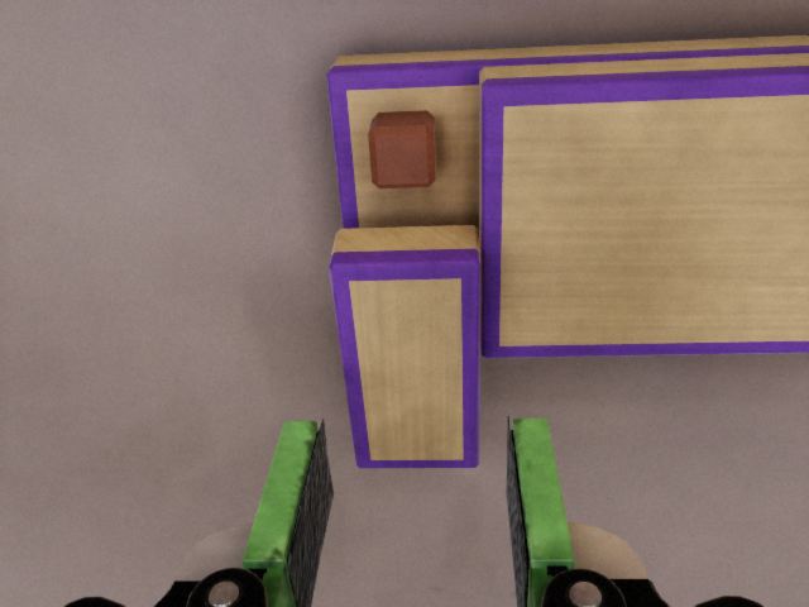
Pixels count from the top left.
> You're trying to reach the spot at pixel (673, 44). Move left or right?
Right
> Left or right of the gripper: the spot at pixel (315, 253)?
Left
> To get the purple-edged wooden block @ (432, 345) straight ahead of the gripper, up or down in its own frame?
Up
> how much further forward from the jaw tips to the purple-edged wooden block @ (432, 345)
19mm
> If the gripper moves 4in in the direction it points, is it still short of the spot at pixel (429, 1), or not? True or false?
False
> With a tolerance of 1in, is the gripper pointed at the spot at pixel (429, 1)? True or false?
False
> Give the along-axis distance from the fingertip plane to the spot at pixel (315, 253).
56mm
